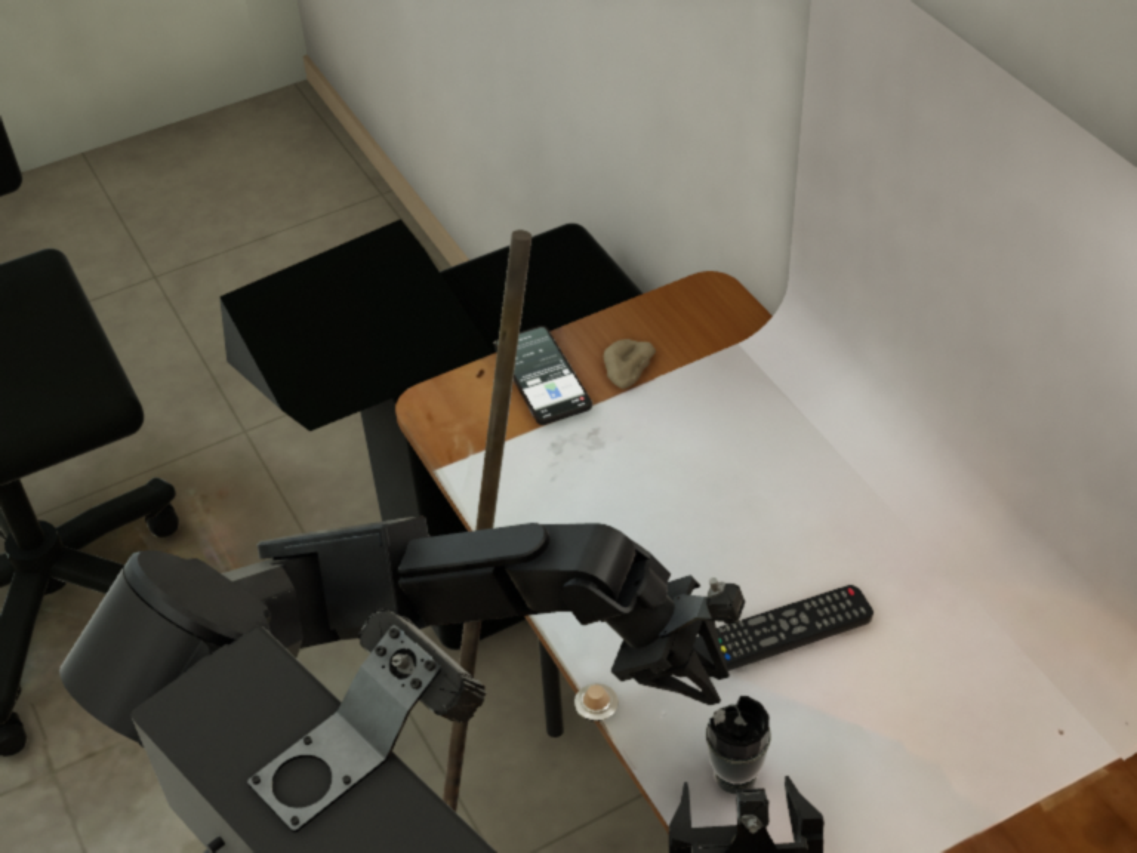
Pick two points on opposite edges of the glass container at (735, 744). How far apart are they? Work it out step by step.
True size: about 6.1 cm
Opposite edges: (707, 747), (771, 741)
Size in pixels = sqrt((771 - 707)^2 + (747 - 741)^2) = 64 px
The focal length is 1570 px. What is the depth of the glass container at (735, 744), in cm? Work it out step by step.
Distance from the camera = focal length * true size / size in pixels = 1570 * 6.1 / 64 = 149.6 cm
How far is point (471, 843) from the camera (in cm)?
100.1
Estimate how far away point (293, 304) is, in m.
2.138
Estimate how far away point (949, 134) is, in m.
1.553
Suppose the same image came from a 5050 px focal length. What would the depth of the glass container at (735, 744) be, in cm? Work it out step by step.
Distance from the camera = focal length * true size / size in pixels = 5050 * 6.1 / 64 = 481.3 cm
